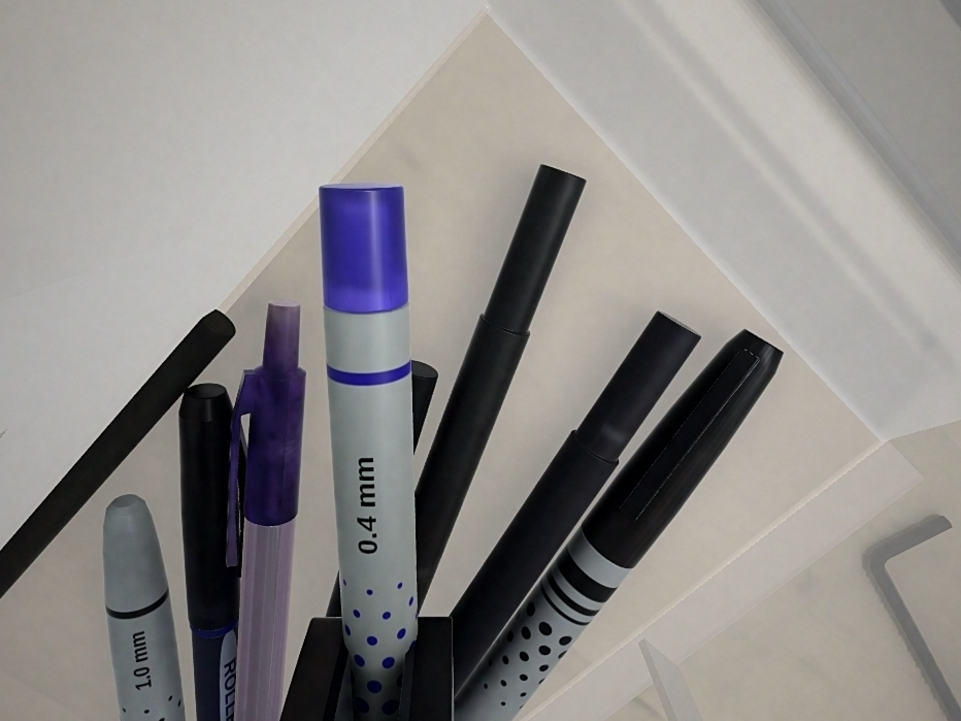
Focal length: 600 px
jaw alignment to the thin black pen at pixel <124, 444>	5.1 cm left / 2.6 cm up
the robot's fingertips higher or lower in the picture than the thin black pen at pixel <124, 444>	lower
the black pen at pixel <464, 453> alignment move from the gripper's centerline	1.3 cm right / 2.5 cm up
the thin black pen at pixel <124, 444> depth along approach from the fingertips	2.5 cm
